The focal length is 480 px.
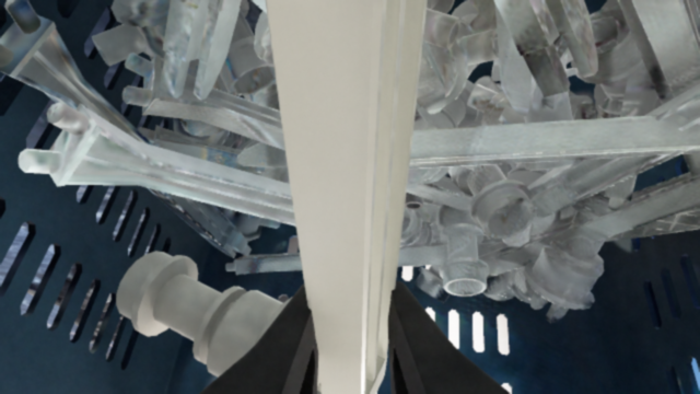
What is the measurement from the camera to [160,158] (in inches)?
5.96

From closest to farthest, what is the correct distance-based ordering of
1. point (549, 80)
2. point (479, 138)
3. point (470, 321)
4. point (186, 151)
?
point (549, 80), point (479, 138), point (186, 151), point (470, 321)

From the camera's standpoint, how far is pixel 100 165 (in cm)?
13.9

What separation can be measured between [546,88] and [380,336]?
85 mm

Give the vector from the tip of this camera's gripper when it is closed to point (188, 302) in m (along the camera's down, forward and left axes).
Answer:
(0.011, 0.050, 0.056)

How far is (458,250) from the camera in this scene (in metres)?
0.302

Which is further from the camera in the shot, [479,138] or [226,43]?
[479,138]

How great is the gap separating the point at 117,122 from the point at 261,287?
0.221 meters

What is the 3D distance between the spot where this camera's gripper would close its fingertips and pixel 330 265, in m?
0.041

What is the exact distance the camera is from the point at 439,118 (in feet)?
0.777

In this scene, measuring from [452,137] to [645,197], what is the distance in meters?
0.103

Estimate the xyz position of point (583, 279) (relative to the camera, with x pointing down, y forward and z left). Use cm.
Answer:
(4.3, 25.3, -12.2)

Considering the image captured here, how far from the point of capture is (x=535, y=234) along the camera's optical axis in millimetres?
282

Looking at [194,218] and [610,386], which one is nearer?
[194,218]

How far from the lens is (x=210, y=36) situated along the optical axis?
0.161 metres

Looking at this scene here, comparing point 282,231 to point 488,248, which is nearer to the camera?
point 488,248

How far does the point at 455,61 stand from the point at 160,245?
206 millimetres

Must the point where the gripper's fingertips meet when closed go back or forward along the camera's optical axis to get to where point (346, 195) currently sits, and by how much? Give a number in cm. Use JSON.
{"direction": "back", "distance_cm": 5.5}

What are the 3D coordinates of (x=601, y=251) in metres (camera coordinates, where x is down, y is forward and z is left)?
(0.039, 0.352, -0.183)

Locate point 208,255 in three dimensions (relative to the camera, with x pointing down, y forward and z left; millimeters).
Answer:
(46, 380, 111)

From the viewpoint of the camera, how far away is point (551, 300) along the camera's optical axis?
260 mm

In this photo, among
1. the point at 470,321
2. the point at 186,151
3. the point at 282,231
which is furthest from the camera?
the point at 282,231

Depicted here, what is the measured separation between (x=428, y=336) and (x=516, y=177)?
8.34 inches

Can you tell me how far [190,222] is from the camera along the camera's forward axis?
279mm

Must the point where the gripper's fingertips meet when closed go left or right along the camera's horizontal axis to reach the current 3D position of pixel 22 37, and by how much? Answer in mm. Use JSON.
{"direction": "left", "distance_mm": 97}

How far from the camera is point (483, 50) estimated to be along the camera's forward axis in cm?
19.3

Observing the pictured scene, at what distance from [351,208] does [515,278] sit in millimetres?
282
